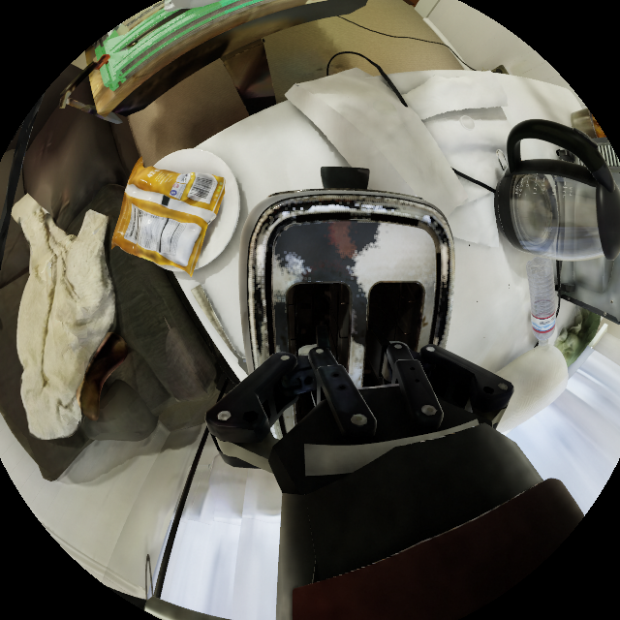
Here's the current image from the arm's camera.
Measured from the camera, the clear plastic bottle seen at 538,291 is 0.287 m away.
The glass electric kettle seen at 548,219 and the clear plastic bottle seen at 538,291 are 0.177 m apart.
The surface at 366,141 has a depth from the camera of 0.220 m.
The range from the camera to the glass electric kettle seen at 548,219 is 0.175 m.
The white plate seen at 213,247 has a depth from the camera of 0.285 m.
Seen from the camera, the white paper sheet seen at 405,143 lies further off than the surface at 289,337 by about 0.090 m.
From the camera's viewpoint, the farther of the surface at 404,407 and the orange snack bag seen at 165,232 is the orange snack bag seen at 165,232.
